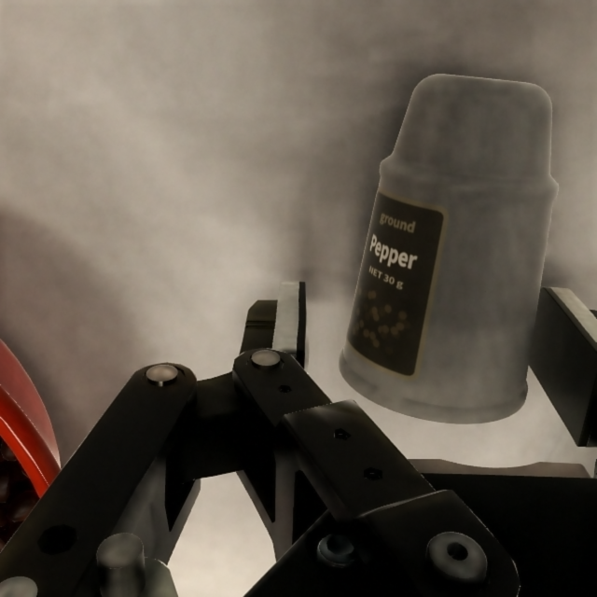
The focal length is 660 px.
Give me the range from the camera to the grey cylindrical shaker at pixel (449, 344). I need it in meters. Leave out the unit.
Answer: 0.138
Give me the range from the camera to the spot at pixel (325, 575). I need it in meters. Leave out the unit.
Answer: 0.081
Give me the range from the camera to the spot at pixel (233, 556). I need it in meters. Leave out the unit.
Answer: 0.220
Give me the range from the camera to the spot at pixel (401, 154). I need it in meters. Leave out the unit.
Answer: 0.140
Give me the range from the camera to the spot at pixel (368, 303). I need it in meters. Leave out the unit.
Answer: 0.148
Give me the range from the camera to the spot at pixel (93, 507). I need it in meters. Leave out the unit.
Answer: 0.089
